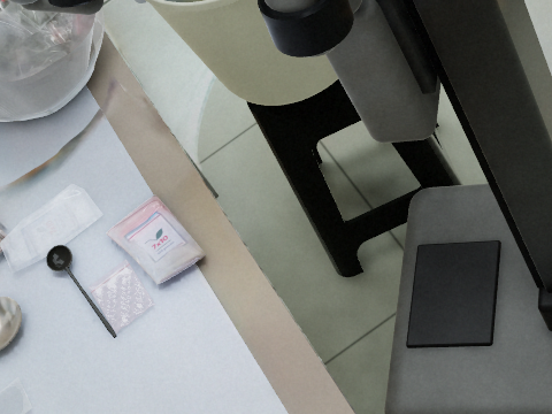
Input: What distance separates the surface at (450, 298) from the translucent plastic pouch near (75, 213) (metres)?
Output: 0.71
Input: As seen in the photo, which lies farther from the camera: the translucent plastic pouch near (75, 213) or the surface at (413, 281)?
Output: surface at (413, 281)
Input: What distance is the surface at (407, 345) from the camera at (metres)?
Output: 2.46
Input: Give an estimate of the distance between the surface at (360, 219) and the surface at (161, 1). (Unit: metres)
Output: 0.70
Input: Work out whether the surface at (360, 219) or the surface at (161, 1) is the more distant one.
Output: surface at (360, 219)
